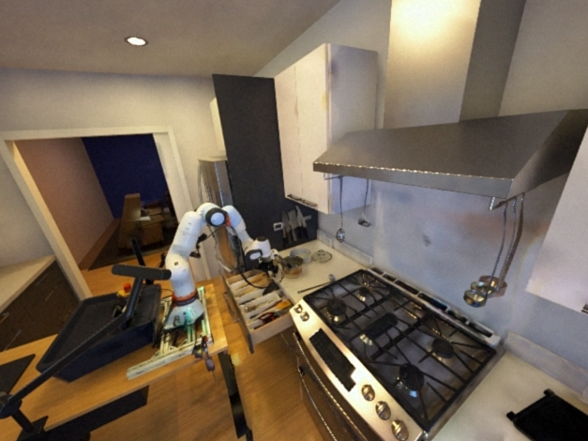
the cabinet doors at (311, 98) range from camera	1192 mm
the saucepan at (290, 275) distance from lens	1531 mm
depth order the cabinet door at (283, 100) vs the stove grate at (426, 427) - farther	the cabinet door
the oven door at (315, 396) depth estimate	1276 mm
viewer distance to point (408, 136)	789 mm
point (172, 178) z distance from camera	2626 mm
